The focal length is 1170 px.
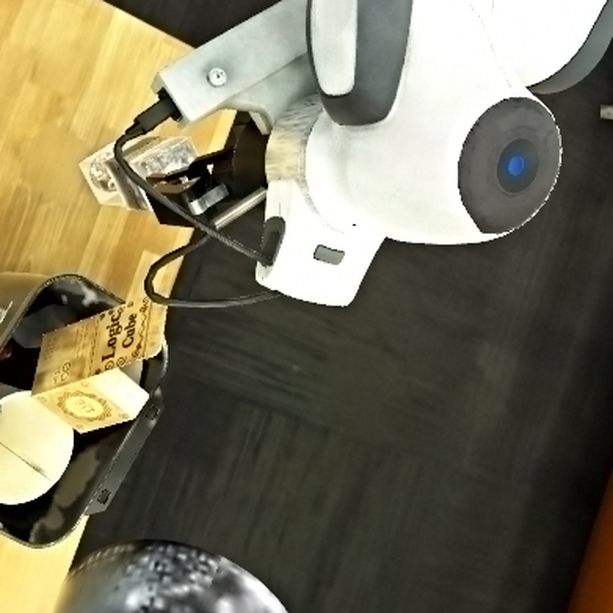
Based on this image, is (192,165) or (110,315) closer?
(192,165)

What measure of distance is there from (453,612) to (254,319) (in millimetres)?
725

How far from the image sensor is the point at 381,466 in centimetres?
215.9

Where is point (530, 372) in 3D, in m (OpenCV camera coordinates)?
(0.433, 0.125, 2.329)

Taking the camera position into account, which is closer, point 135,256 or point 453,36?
point 453,36

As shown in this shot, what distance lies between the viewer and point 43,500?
0.934 m

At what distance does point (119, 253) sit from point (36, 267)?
0.080 meters

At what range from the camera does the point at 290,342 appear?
202.7cm

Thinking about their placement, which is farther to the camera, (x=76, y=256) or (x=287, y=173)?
(x=76, y=256)

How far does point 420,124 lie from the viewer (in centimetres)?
59.7

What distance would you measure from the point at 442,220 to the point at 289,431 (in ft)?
4.811

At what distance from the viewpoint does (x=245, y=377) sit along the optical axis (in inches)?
78.18

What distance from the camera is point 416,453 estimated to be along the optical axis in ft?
7.214

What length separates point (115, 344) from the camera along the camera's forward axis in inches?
34.07

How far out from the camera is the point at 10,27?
38.64 inches

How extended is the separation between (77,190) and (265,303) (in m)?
0.973

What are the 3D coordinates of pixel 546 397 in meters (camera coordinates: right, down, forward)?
(0.468, 0.175, 2.358)
